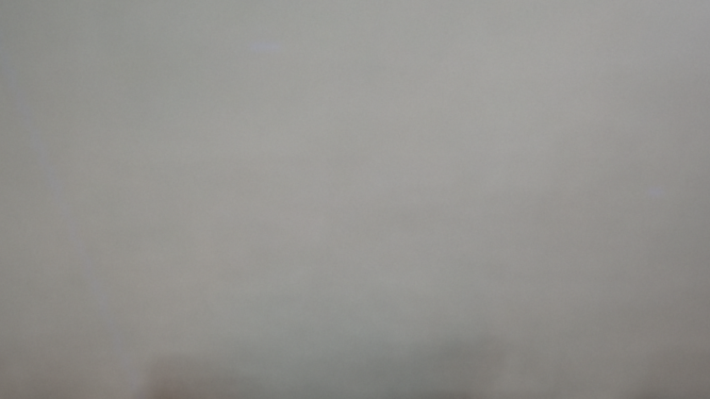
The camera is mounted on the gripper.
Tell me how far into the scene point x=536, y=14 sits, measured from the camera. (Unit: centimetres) 7.5 cm.
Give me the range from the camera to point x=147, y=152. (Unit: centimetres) 8.1 cm.
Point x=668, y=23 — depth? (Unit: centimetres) 7.6 cm.
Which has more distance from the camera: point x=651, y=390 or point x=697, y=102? Point x=651, y=390.
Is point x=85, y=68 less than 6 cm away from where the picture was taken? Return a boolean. False
